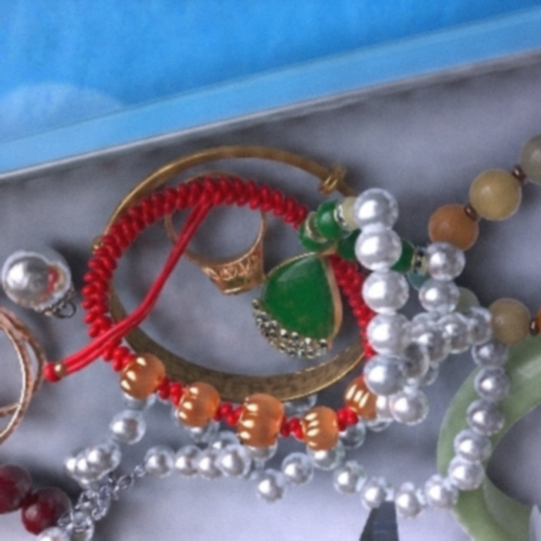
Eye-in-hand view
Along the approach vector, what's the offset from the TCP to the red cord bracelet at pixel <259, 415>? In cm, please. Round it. About 6 centimeters
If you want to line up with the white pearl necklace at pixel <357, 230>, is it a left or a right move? Left
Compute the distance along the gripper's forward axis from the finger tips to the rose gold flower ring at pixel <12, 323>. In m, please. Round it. About 0.08 meters
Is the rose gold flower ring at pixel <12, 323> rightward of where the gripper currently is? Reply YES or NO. NO
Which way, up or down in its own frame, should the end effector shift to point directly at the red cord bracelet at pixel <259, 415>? Down
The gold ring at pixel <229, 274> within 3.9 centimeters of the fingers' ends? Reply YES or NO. NO
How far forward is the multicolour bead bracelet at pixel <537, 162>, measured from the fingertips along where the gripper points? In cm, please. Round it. About 6 centimeters
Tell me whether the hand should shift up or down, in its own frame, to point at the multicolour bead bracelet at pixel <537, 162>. Up
